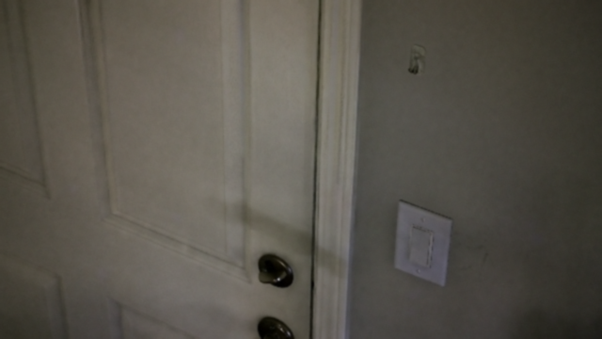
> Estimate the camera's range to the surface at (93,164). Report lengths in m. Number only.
2.10
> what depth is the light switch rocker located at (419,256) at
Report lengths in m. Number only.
1.81
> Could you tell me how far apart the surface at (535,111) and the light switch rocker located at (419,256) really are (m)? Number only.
0.32
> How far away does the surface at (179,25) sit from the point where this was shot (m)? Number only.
1.83
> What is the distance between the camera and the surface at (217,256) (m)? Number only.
2.09
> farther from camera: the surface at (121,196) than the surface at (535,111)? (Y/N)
Y.
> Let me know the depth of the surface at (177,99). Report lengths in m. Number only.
1.92
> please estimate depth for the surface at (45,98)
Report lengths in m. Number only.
2.07
